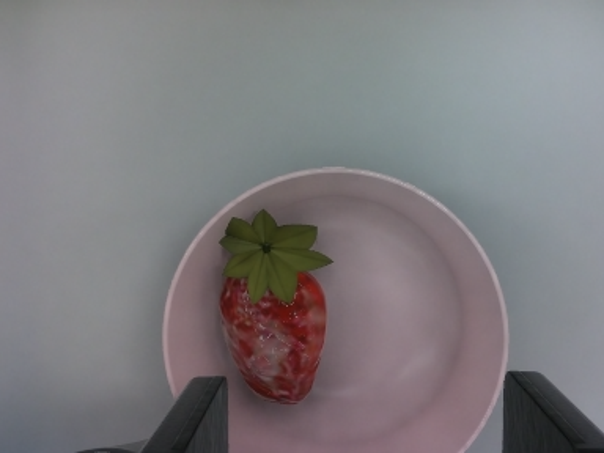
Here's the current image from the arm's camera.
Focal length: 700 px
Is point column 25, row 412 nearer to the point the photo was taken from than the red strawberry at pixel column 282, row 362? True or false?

false

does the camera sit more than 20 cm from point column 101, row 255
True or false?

true

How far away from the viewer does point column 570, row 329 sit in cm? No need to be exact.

around 28 cm

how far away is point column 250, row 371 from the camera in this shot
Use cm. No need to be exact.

around 26 cm

